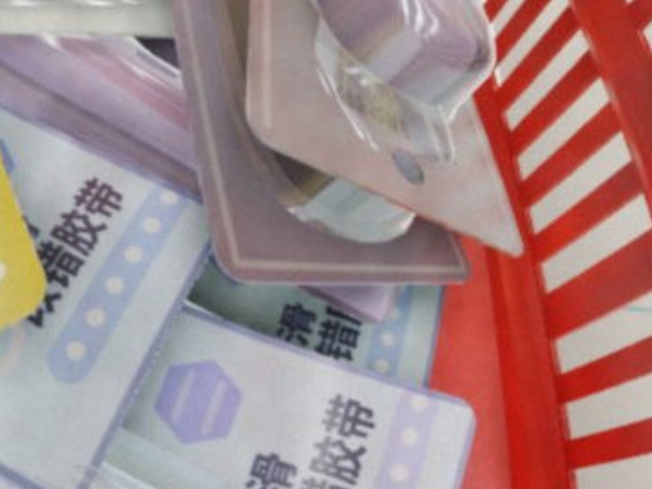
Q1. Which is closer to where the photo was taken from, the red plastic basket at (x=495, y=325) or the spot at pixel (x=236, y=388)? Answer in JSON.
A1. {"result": "spot at pixel (x=236, y=388)"}

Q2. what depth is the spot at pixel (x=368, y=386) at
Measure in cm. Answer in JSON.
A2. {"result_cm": 9.1}

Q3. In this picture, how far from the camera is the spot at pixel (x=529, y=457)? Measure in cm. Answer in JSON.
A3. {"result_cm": 10.9}

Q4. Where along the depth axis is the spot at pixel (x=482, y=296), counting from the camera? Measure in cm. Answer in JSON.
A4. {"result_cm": 12.9}

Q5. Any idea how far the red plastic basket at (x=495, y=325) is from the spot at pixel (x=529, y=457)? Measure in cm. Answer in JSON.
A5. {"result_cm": 3.1}

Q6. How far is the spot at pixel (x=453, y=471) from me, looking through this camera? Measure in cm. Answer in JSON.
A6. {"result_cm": 8.8}

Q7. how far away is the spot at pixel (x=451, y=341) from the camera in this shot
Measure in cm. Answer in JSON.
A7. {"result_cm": 12.3}

